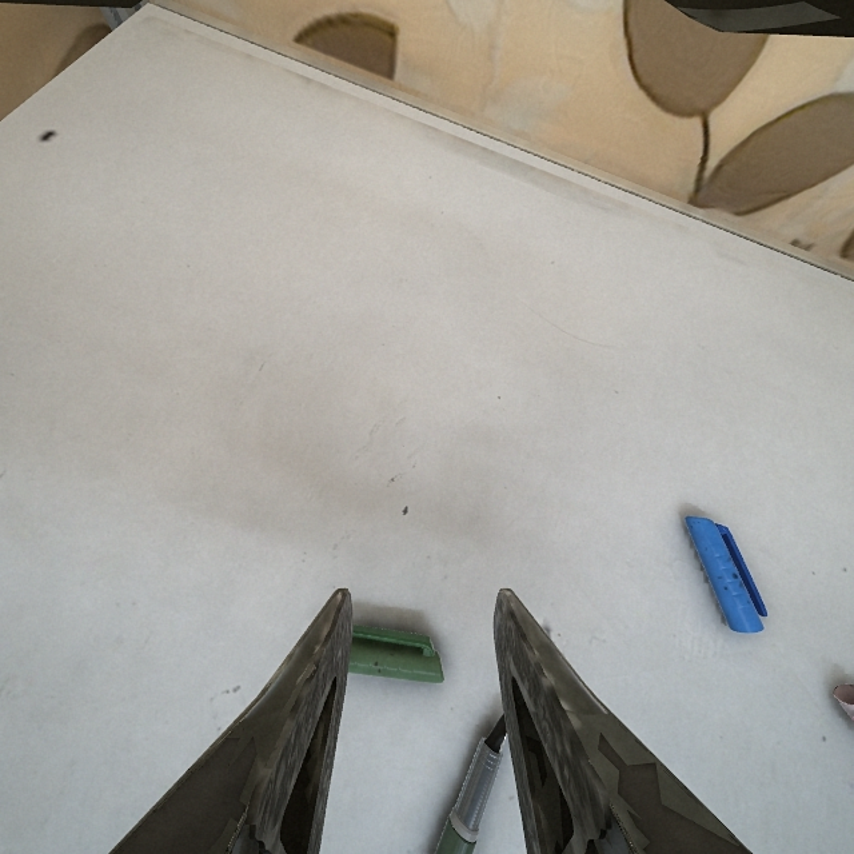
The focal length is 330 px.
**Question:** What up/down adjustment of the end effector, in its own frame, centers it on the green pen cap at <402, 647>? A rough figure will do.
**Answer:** The gripper should go 6 cm down.

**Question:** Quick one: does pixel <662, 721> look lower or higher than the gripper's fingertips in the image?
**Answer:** In the image, pixel <662, 721> appears lower than the gripper's fingertips.

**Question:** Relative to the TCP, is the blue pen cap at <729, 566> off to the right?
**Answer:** Yes

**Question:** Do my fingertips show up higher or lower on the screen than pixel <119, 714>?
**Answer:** In the image, the fingertips appear higher than pixel <119, 714>.

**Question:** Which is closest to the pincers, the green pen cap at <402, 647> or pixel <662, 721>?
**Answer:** It's the green pen cap at <402, 647>.

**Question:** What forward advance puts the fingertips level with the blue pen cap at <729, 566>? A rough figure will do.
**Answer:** 5 cm or so.

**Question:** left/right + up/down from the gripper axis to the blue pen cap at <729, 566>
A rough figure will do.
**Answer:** Go 15 cm right and 5 cm down.

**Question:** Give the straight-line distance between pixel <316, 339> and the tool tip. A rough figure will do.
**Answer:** Looks like 15 cm.

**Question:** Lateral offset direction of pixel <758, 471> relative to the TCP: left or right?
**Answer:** From what I can see, right.

